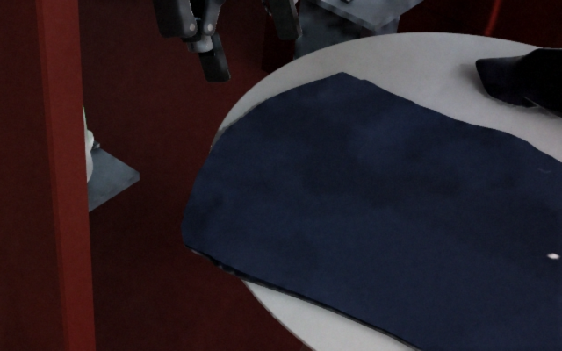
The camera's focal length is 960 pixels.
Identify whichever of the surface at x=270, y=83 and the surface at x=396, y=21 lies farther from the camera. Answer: the surface at x=396, y=21
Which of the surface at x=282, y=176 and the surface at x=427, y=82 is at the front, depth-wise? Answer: the surface at x=282, y=176
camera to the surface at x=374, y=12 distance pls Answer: 1.60 m
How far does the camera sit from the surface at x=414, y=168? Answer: 1.30 m
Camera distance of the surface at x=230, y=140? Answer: 1.30 m
